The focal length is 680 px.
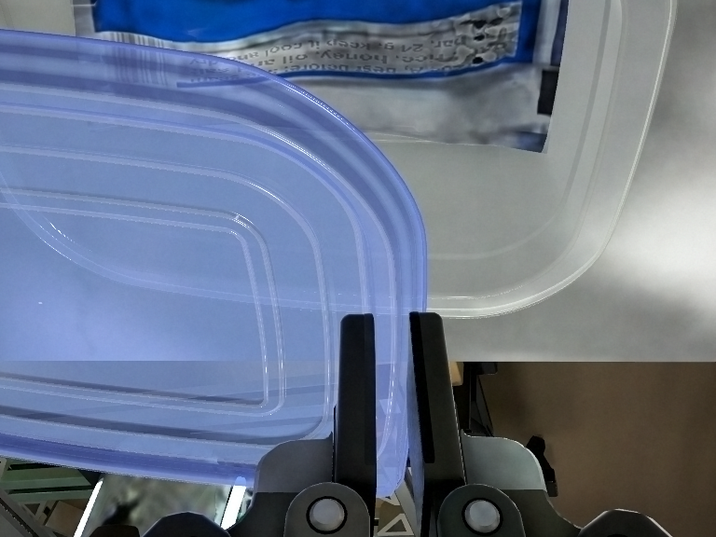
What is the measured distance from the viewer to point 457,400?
1.885ft

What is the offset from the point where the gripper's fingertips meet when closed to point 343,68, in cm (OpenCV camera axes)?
(-1.0, -6.8, 4.2)

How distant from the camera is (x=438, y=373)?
0.386 feet

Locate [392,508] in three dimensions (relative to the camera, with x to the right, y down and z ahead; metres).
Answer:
(0.035, 0.242, 0.684)

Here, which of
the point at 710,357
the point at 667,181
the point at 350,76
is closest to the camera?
the point at 350,76

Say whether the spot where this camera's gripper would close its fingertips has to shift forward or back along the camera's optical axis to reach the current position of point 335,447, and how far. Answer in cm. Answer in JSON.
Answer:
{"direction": "back", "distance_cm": 2.7}

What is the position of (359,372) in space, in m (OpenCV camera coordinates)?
(0.000, 0.018, 0.118)

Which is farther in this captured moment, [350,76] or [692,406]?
[692,406]

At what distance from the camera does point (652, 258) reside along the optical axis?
243 millimetres

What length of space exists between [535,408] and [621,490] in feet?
1.351

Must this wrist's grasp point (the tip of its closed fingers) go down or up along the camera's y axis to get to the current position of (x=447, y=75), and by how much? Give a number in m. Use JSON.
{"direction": "up", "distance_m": 0.065}

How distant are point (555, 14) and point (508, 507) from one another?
128 mm

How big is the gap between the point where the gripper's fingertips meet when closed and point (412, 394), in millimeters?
16

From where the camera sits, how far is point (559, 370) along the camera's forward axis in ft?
5.210

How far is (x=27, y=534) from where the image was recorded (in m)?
0.803

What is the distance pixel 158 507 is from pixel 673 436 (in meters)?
1.464

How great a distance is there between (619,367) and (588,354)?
54.49 inches

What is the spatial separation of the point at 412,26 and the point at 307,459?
0.369 feet

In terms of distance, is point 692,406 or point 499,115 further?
point 692,406

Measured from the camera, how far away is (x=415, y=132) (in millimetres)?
181

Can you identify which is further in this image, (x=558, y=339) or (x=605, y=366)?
(x=605, y=366)

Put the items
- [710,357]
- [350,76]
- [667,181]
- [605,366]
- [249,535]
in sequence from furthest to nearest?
[605,366], [710,357], [667,181], [350,76], [249,535]

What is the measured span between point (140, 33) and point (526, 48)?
103mm

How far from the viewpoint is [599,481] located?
1.838 meters

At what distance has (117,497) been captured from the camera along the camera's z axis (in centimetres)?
59.6

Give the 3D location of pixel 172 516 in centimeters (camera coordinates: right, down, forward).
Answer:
(-2.6, 3.5, 9.5)

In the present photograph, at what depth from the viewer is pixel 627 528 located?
0.093 meters
